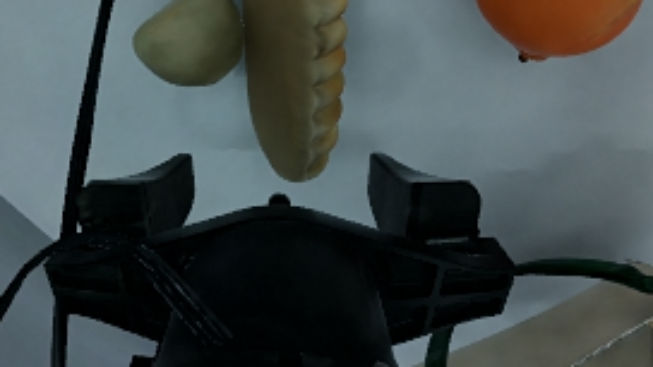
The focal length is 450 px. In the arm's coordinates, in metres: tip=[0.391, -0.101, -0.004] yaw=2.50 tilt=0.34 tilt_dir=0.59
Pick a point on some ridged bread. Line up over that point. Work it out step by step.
Ridged bread: pixel (291, 32)
Going straight down, the gripper lands at: (290, 126)
Error right in the picture ≈ 0.001 m
Error up in the picture ≈ 0.054 m
Picture right, in the arm's axes = (cos(yaw), sin(yaw)) = (cos(2.50), sin(2.50)) = (-0.801, 0.598)
Picture up, in the arm's axes = (-sin(yaw), cos(yaw)) = (-0.598, -0.801)
Move = error right · picture right + error up · picture up = 0.001 · (-0.801, 0.598) + 0.054 · (-0.598, -0.801) = (-0.033, -0.043) m
Goal = tip + move = (0.391, -0.101) + (-0.033, -0.043) = (0.358, -0.144) m
Distance to move = √((-0.033)² + (-0.043)²) = 0.054 m
Lined up before the move (within 0.02 m)? 0.054 ≥ 0.02, so no
